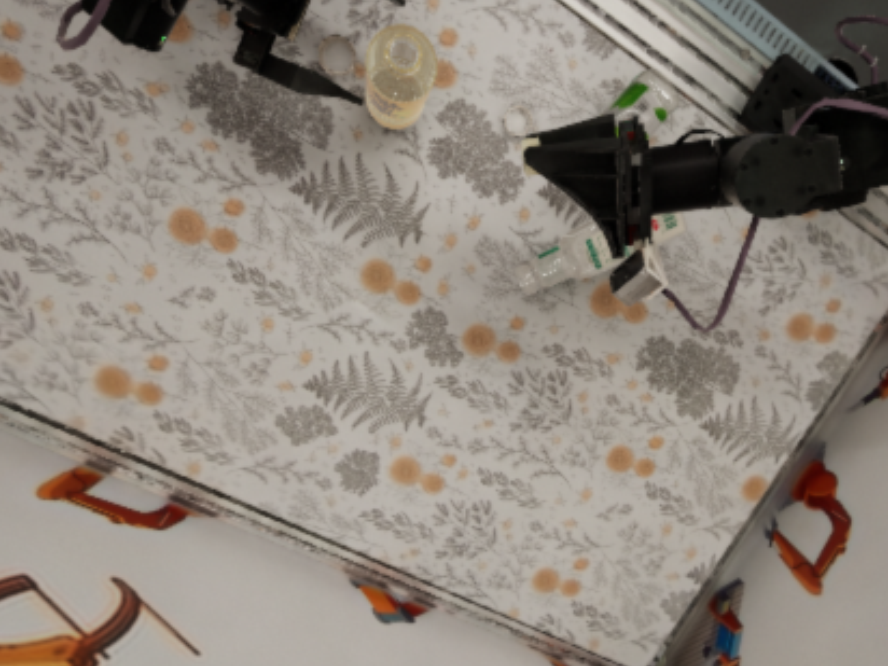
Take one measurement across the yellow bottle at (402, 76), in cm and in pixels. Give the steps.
Physical size: about 6.1 cm
Edge pixels: (366, 76), (437, 76)
Apparent size = 437 - 366 = 71 px
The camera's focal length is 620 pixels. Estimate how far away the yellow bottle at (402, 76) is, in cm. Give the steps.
Depth = focal length * physical size / apparent size = 620 * 6.1 / 71 = 53.3 cm
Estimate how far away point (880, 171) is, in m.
0.479
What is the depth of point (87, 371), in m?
0.717
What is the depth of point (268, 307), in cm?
73.2
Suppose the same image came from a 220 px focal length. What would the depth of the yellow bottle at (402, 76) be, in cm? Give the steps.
Depth = focal length * physical size / apparent size = 220 * 6.1 / 71 = 18.9 cm
